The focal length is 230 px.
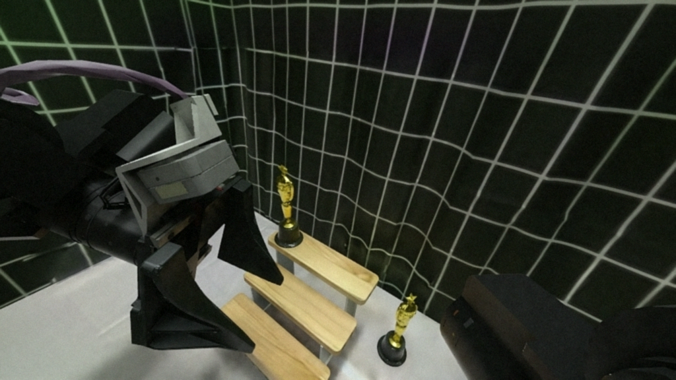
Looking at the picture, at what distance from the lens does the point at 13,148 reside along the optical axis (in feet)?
0.431

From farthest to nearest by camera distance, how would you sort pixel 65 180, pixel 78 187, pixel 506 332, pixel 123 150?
pixel 123 150 → pixel 78 187 → pixel 65 180 → pixel 506 332

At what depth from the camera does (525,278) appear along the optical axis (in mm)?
147

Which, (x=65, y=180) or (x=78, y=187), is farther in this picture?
(x=78, y=187)

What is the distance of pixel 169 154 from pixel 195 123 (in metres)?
0.033

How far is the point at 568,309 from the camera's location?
4.89 inches

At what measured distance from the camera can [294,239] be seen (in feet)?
1.290

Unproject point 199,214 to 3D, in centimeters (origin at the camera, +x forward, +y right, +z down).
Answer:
(18.4, -10.9, 2.0)

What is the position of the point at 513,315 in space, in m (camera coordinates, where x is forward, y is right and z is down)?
(0.119, 0.090, 0.064)

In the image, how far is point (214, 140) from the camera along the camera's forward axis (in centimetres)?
17.0

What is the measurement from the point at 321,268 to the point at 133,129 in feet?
0.918

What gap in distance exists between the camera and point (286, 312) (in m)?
0.342

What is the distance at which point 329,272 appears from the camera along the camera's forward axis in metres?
0.355

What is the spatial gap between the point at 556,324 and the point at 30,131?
304 millimetres

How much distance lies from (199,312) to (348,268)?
23.5cm

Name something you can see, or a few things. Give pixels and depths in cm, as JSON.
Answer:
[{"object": "gold trophy", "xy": [284, 238], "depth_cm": 38.9}]

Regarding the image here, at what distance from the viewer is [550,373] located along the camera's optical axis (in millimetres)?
94

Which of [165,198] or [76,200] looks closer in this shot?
[165,198]
